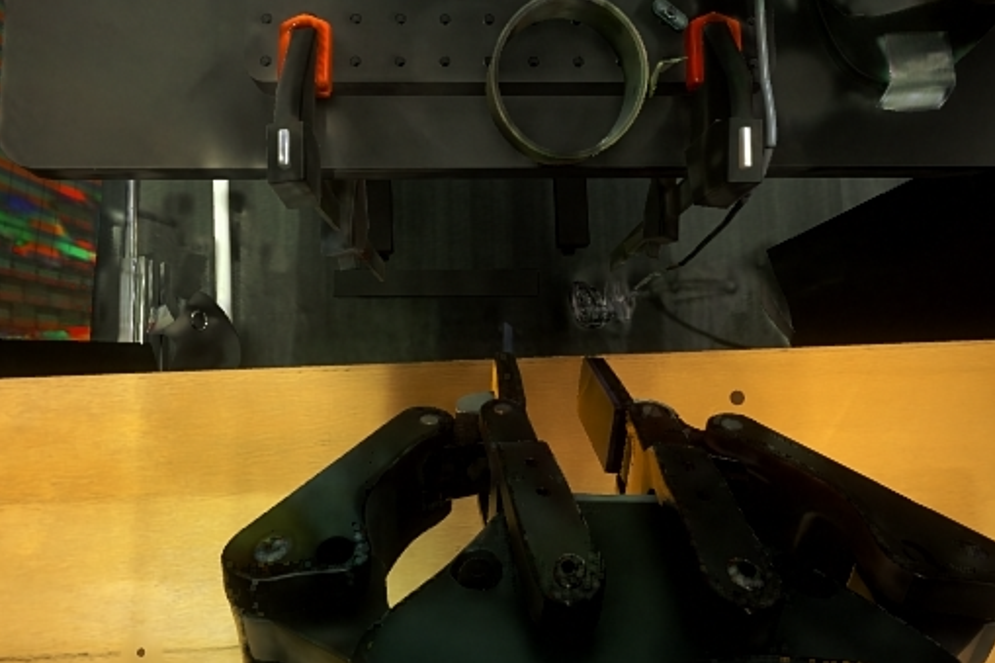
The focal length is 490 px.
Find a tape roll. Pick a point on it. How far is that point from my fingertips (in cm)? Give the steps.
Where the fingertips would meet: at (546, 381), depth ≈ 17.1 cm
Tape roll: at (575, 8), depth ≈ 26.3 cm
Ahead = object depth - fingertip depth = 26.3 - 17.1 = 9.2 cm
Right of the fingertips ≈ 2.7 cm
Down from the fingertips ≈ -19.2 cm
Distance = √(ahead² + right² + down²) = √(9.2² + 2.7² + (-19.2)²) = 21.5 cm
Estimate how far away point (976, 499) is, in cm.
26.5
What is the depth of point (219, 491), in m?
0.259
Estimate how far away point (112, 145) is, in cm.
28.7
